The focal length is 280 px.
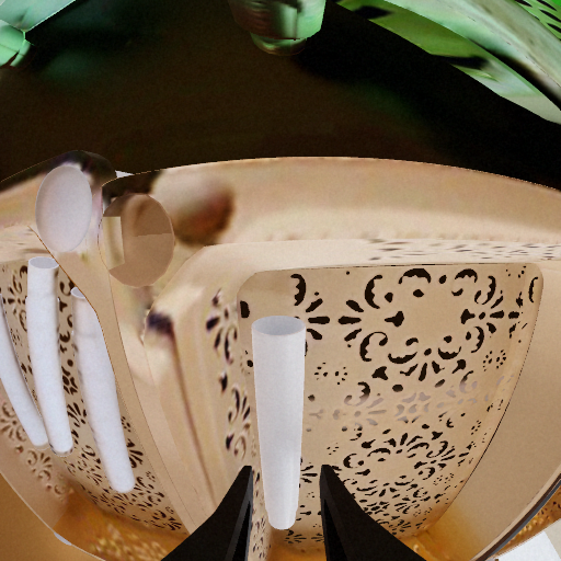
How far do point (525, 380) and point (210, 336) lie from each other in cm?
16.4

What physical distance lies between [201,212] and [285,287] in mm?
59

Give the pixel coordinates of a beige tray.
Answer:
(179, 361)

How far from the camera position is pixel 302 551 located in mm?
150

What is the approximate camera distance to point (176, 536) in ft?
0.506

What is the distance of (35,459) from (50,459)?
1.7 centimetres

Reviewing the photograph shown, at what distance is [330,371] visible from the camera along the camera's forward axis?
4.31 inches

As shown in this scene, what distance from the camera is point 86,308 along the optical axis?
0.296ft

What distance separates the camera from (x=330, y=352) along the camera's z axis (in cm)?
10.7

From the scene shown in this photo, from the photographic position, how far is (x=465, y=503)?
12.4 centimetres

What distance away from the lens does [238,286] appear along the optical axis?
99mm

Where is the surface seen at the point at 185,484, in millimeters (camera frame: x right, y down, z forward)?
(-29, 63, 66)

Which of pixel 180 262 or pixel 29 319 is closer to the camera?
pixel 180 262

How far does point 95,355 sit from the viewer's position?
0.096m

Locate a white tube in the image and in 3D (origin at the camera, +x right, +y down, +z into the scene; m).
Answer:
[43, 329], at (-0.113, 0.023, 0.096)

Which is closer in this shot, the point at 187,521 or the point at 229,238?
the point at 229,238

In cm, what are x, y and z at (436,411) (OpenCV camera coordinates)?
(7.9, 6.6, 11.4)

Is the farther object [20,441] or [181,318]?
[20,441]

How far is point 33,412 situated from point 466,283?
26.8 cm
